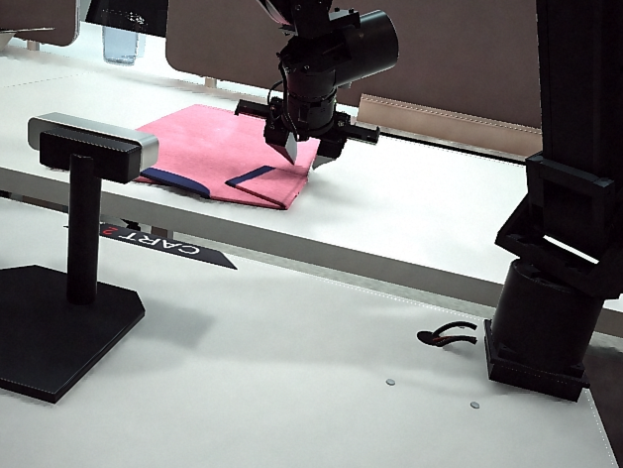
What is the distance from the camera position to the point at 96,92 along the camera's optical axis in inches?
40.01

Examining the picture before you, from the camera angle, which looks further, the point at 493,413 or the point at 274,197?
the point at 274,197

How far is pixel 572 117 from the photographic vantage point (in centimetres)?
34.6

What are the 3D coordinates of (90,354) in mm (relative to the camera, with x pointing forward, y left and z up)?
(338, 122, -67)

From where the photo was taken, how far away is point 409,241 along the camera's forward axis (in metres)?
0.62

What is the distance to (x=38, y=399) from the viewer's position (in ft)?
1.00

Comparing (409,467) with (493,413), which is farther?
(493,413)

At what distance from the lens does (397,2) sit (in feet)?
3.72

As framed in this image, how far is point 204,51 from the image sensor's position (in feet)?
4.04

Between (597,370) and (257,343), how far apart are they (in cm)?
190.9

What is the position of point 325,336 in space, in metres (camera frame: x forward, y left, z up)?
(0.410, -0.009, -0.069)

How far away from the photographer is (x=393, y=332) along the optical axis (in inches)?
16.95

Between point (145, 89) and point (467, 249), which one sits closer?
point (467, 249)

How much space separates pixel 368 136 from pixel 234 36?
0.62 metres

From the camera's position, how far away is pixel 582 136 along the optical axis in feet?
1.13

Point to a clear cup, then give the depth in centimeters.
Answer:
[113,33], 127.1 centimeters

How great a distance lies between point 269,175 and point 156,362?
1.277 ft

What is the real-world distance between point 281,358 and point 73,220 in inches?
5.90
